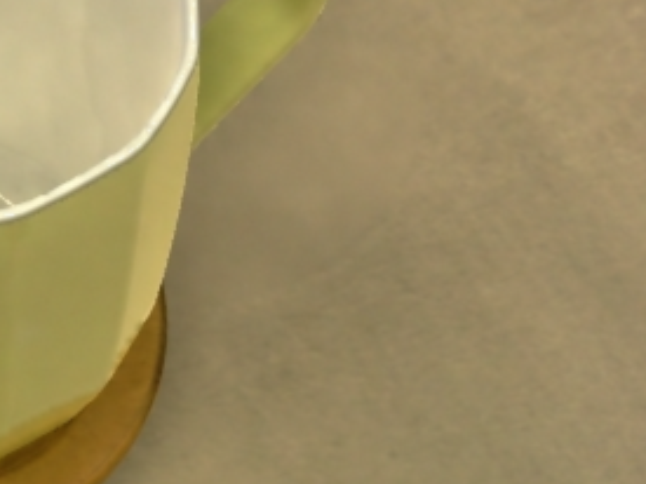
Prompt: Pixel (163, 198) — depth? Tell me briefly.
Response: Around 0.665 metres.

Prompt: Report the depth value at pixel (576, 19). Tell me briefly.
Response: Roughly 0.794 metres.

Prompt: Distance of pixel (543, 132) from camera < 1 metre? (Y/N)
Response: Y

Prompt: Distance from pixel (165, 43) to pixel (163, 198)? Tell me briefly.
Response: Best guess: 0.029 metres.

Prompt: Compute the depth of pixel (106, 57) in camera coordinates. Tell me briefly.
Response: Around 0.707 metres.

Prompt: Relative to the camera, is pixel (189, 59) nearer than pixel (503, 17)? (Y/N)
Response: Y

